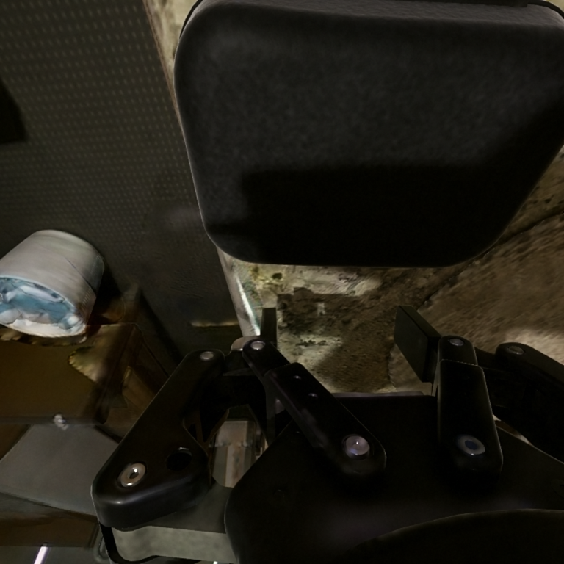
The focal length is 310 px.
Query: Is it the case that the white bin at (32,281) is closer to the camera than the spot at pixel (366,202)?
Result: no
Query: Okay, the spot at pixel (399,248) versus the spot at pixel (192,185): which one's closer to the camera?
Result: Should be the spot at pixel (399,248).
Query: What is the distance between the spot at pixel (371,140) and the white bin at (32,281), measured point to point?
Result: Somewhere around 1465 mm.
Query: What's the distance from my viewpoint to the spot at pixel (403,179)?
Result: Looks like 108 mm.
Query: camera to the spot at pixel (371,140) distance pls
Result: 99 mm or so.
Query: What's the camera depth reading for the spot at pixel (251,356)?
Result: It's roughly 110 mm from the lens.
